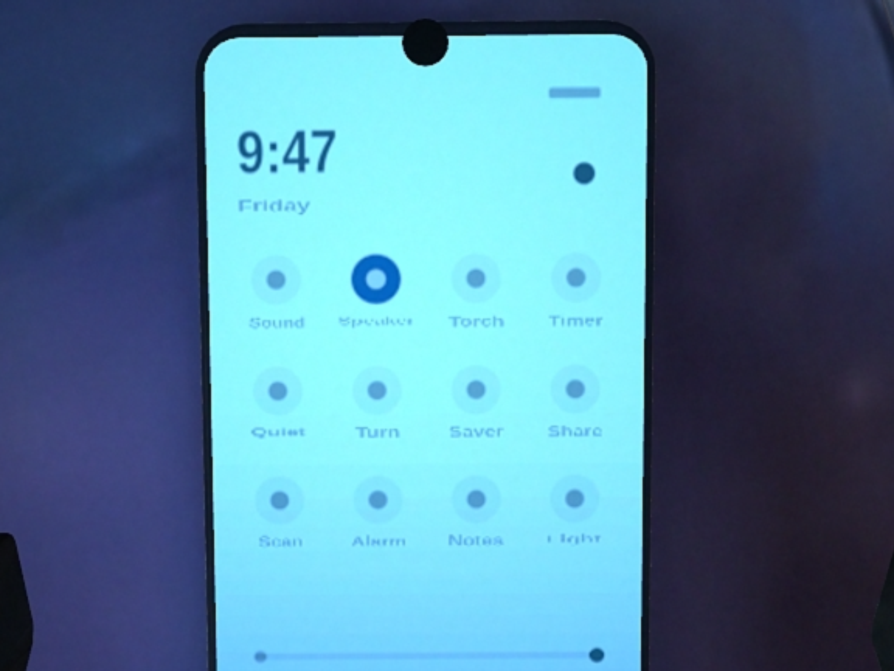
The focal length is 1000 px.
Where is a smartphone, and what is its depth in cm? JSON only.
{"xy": [348, 449], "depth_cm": 15.8}
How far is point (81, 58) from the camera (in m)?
0.16
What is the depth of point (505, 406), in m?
0.16
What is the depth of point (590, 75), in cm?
15.3
